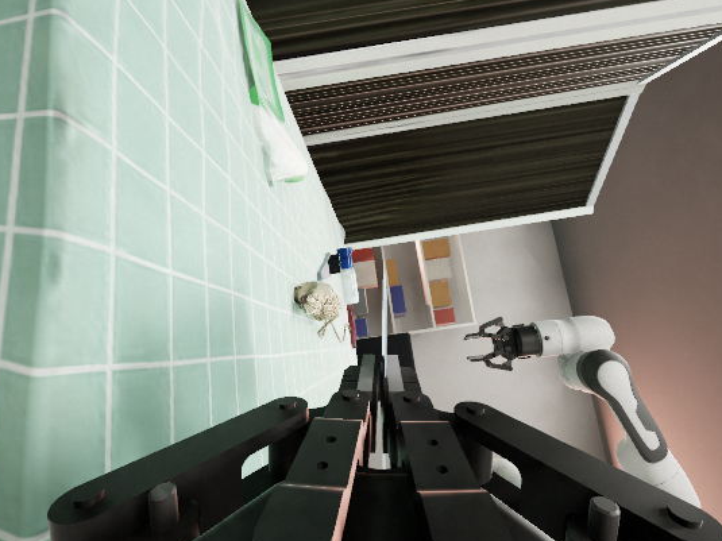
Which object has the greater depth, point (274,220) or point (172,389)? point (274,220)
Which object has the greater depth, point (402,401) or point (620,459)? point (620,459)
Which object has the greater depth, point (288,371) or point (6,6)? point (288,371)
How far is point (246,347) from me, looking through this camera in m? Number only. 0.288
